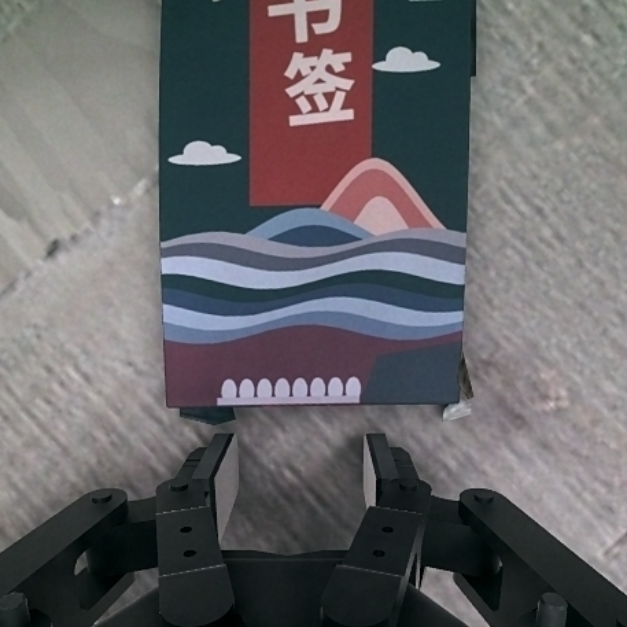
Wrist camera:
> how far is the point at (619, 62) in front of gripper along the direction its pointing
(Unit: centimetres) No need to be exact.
4 centimetres or so.
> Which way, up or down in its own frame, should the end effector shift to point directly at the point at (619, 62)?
Move up.
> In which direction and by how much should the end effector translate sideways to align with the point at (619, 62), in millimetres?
I'd say 109 millimetres to the right.
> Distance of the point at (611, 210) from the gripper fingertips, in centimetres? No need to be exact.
Something like 14 centimetres.
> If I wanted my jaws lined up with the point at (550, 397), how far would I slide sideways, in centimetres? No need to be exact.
About 9 centimetres to the right, I think.
